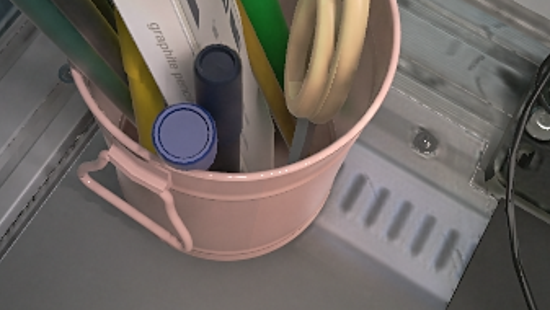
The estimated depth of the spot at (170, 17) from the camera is 180 mm.
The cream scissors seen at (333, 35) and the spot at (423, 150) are 122 mm apart.
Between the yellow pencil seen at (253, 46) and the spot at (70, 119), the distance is 108 mm.
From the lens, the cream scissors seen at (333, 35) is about 236 mm away.
